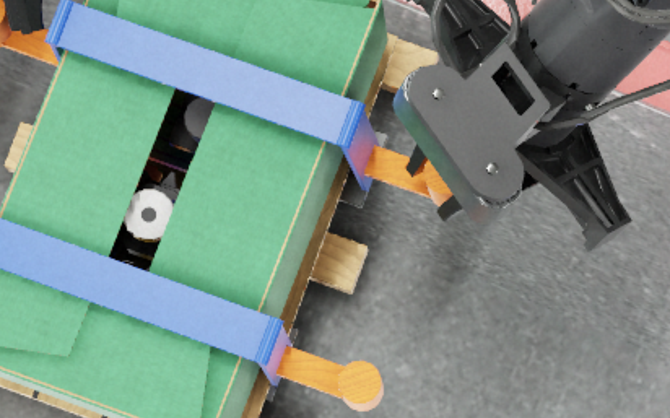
Give the depth of the blue bracket at [69, 23] relative to the camera. Tell me briefly. Depth: 1.82 meters.
What's the depth of the spot at pixel [169, 17] in this frame? Answer in a sentence. Its depth is about 1.83 meters.
For this image, determine the depth of the spot at pixel [182, 316]. Answer in a sentence. The spot at pixel [182, 316] sits about 1.80 meters away.
I'd like the distance from the camera to the spot at pixel [436, 5]. Tell me briefly. About 1.76 meters from the camera.
depth from camera for the spot at pixel [604, 230]
Answer in a sentence. I'd estimate 1.79 meters.
